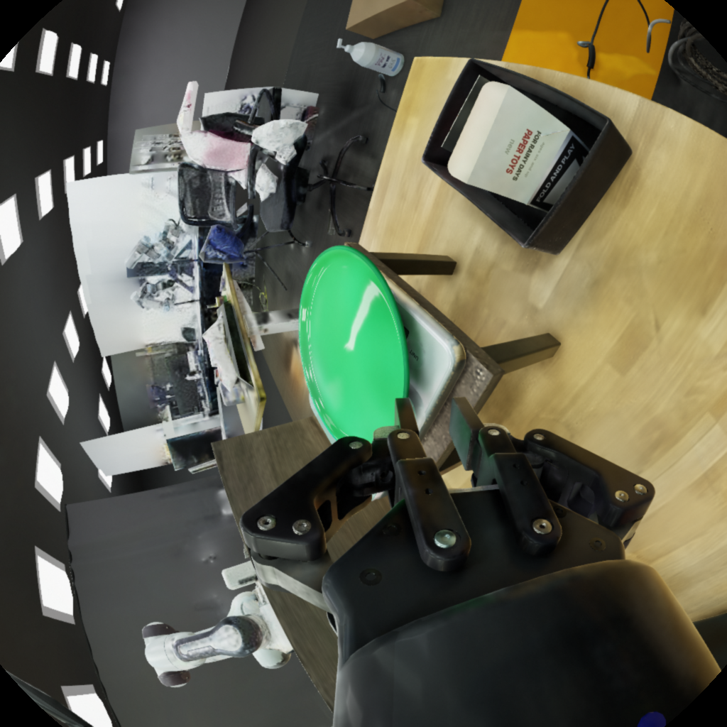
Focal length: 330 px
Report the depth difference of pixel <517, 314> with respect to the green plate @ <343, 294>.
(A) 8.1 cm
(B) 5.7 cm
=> B
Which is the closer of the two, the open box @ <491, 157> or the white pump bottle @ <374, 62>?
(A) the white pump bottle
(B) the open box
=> B
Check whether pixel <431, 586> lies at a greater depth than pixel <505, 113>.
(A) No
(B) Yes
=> A
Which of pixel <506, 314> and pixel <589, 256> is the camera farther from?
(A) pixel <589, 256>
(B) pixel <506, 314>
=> B
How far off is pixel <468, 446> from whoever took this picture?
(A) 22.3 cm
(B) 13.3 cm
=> B
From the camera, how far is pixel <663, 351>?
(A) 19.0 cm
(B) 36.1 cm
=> A
